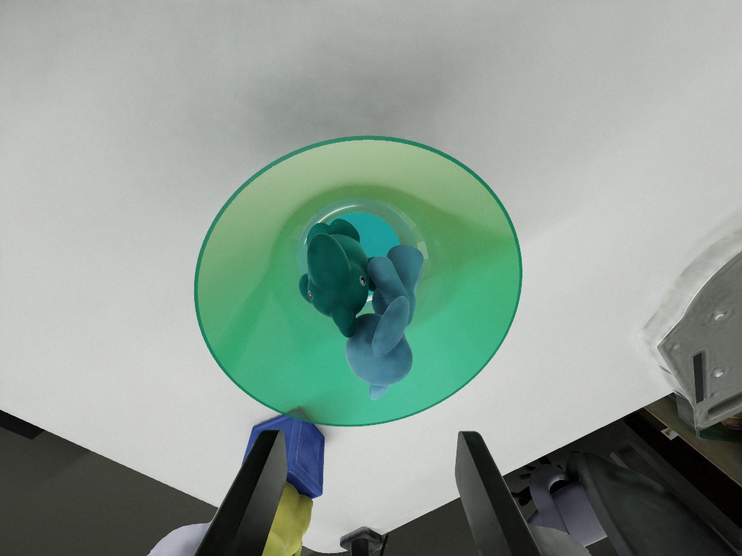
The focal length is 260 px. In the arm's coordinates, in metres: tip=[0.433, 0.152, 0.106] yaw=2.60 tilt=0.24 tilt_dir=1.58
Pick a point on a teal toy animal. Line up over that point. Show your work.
Teal toy animal: at (342, 284)
Where the gripper would land: (359, 358)
Error right in the image: about -0.006 m
Error up in the image: about 0.036 m
Image right, in the arm's axes = (cos(yaw), sin(yaw)) = (cos(2.60), sin(2.60)) = (-0.857, 0.516)
Image up, in the arm's axes = (-sin(yaw), cos(yaw)) = (-0.516, -0.857)
Move = error right * image right + error up * image up = -0.006 * (-0.857, 0.516) + 0.036 * (-0.516, -0.857) = (-0.013, -0.034) m
Goal = tip + move = (0.433, 0.152) + (-0.013, -0.034) = (0.420, 0.118) m
Length of the move = sqrt((-0.013)^2 + (-0.034)^2) = 0.036 m
Already lined up (within 0.02 m)? 0.036 >= 0.02, so no
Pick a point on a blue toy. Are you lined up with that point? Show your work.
Blue toy: at (379, 365)
Where the gripper would land: (359, 358)
Error right in the image: about 0.009 m
Error up in the image: about -0.002 m
Image right, in the arm's axes = (cos(yaw), sin(yaw)) = (cos(2.60), sin(2.60)) = (-0.857, 0.516)
Image up, in the arm's axes = (-sin(yaw), cos(yaw)) = (-0.516, -0.857)
Move = error right * image right + error up * image up = 0.009 * (-0.857, 0.516) + (-0.002) * (-0.516, -0.857) = (-0.007, 0.006) m
Goal = tip + move = (0.433, 0.152) + (-0.007, 0.006) = (0.426, 0.158) m
Length of the move = sqrt((-0.007)^2 + 0.006^2) = 0.009 m
Lined up (within 0.02 m)? 0.009 < 0.02, so yes
